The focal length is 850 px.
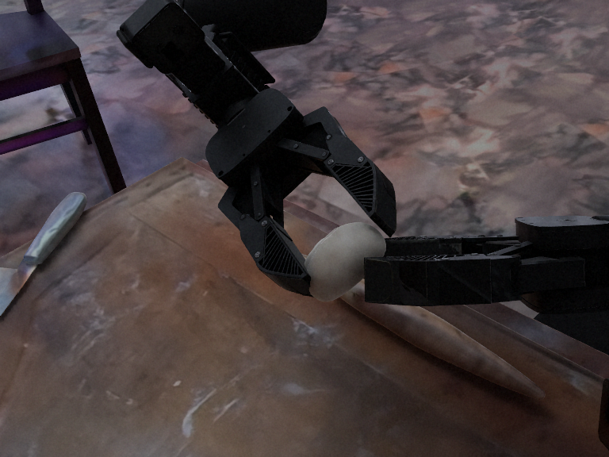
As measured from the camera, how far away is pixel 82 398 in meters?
0.758

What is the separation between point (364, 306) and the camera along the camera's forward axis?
783 millimetres

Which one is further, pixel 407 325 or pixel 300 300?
pixel 300 300

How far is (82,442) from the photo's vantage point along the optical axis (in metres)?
0.716

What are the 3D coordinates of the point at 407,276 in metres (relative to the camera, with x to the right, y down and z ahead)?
(0.058, 0.027, 0.478)

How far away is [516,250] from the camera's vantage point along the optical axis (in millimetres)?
501

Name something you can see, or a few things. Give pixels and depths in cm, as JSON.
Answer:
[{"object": "rolling pin", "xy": [442, 336], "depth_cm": 72.5}, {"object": "chair", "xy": [42, 43], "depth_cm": 190.9}, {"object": "metal cleaver", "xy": [38, 249], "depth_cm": 92.3}]

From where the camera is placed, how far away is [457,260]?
1.549 feet

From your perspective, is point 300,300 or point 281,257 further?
point 300,300

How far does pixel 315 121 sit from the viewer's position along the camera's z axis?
60.9cm

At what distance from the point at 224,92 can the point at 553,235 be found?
27.3 cm

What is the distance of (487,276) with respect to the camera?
1.549 feet

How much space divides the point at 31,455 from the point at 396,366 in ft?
1.044

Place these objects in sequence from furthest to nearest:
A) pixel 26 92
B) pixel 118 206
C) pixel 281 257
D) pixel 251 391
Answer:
pixel 26 92
pixel 118 206
pixel 251 391
pixel 281 257

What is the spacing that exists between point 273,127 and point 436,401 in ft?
0.896

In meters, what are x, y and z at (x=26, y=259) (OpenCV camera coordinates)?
(-0.300, 0.033, 0.919)

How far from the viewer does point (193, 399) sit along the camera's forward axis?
2.432ft

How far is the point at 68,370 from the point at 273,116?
0.341 metres
